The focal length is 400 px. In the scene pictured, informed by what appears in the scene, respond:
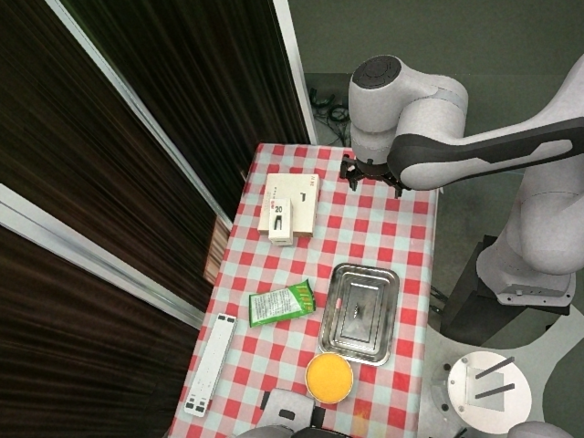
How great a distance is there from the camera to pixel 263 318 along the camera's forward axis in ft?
3.505

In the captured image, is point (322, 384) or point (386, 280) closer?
point (322, 384)

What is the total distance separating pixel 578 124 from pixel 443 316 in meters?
1.334

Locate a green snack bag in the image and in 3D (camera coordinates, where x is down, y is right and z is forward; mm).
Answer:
[295,301], at (220, 9, 1064)

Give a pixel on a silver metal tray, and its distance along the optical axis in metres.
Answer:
[372,322], 1.039 metres

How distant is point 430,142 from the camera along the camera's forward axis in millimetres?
536

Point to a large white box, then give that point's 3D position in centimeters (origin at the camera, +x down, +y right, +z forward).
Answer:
[289, 188], at (-9.4, -0.7, 123.2)

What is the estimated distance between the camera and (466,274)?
119.7 centimetres

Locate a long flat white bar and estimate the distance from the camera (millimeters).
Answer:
[197, 407], 1012 millimeters

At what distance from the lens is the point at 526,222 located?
28.28 inches

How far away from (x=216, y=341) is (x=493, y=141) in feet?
2.807

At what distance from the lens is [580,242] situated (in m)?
0.650

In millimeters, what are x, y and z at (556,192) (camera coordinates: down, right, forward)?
(-47, 462, 699)

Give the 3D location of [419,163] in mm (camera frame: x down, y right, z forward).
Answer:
(-75, 173, 544)

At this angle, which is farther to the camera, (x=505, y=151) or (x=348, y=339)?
(x=348, y=339)

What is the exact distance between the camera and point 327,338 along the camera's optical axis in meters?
1.039

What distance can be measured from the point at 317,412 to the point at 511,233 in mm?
562

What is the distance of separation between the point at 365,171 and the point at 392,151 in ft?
0.598

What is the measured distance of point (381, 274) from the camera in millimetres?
1086

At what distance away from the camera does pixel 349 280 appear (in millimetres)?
1102

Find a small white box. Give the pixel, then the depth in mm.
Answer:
(280, 238), 1107 mm

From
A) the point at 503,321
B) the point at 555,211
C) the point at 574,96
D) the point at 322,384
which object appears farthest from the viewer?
the point at 503,321
